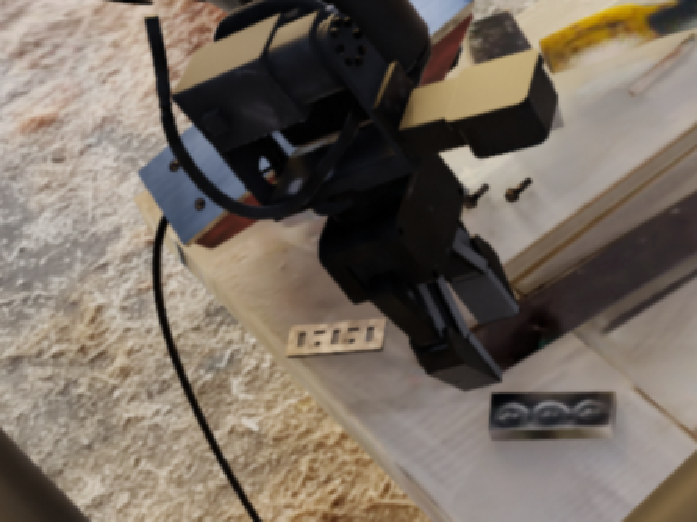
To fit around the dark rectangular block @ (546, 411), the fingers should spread 3.0cm.
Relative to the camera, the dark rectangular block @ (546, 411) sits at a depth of 91.7cm.
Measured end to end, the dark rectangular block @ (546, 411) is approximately 7.9cm.
